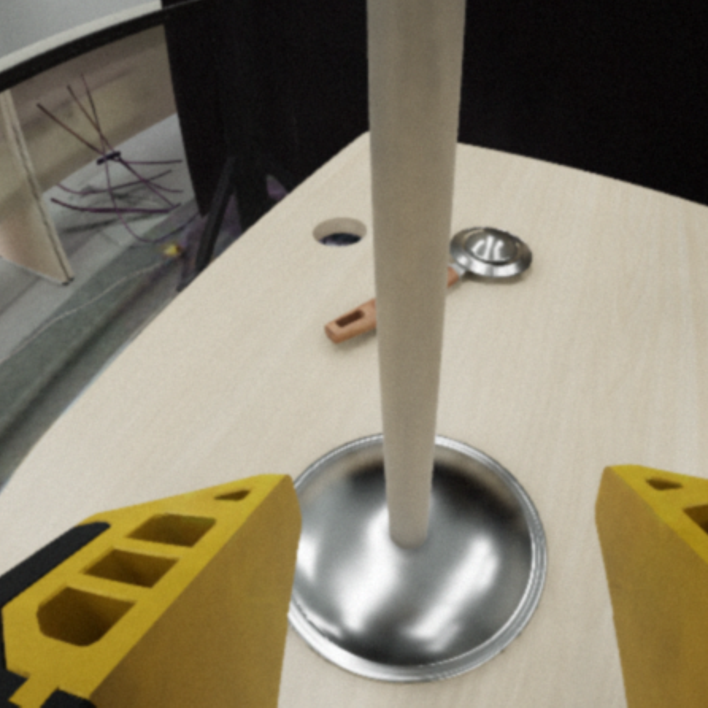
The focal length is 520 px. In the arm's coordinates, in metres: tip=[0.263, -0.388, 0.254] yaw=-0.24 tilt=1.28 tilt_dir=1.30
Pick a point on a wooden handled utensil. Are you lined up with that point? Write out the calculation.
Wooden handled utensil: pixel (499, 240)
Going straight down, the gripper lands at: (416, 657)
Error right in the picture: about 0.066 m
Error up in the picture: about 0.315 m
Picture right, in the arm's axes = (cos(yaw), sin(yaw)) = (cos(-0.24), sin(-0.24)) = (0.971, -0.238)
Picture up, in the arm's axes = (-sin(yaw), cos(yaw)) = (0.238, 0.971)
Move = error right * picture right + error up * picture up = 0.066 * (0.971, -0.238) + 0.315 * (0.238, 0.971) = (0.139, 0.290) m
New position = tip + move = (0.263, -0.388) + (0.139, 0.290) = (0.402, -0.098) m
Length of the move = sqrt(0.139^2 + 0.290^2) = 0.322 m
Lined up (within 0.02 m)? 0.322 >= 0.02, so no
